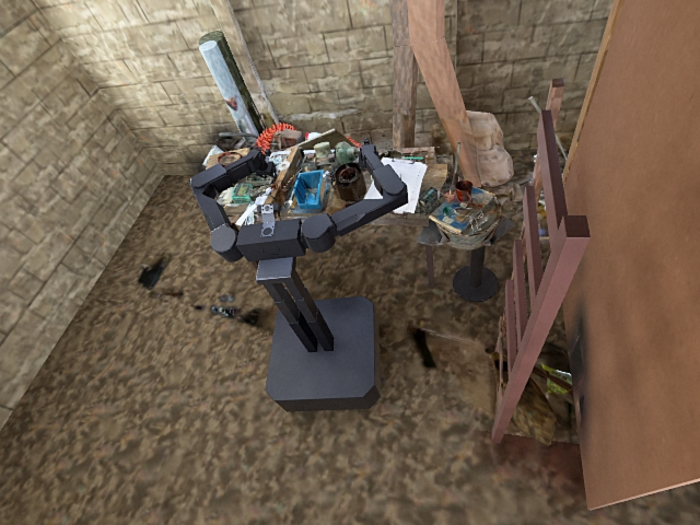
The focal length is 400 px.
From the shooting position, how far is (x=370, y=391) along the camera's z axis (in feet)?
6.726

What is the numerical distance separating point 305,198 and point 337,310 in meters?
0.680

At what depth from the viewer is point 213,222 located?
1.716 metres

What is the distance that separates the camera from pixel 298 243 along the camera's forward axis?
1.589m

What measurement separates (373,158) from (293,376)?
1237mm

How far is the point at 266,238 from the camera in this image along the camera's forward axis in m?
1.595

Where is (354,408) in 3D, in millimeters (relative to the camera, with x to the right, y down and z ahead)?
(27, 808, 2189)

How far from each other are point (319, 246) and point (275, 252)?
193 millimetres

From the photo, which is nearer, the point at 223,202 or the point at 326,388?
the point at 326,388

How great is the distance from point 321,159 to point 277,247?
0.931m

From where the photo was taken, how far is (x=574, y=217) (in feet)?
2.395

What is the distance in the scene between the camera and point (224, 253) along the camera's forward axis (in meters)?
1.639

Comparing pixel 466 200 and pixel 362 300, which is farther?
pixel 362 300

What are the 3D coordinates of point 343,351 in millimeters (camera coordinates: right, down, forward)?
(-33, 494, 2194)

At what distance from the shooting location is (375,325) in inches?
91.50

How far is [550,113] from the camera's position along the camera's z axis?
0.984 m

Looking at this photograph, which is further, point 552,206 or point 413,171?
point 413,171

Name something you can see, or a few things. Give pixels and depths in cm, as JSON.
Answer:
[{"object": "blue plastic parts bin", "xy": [303, 182], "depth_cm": 225.3}, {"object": "motor stator housing", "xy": [351, 183], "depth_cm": 205.0}]
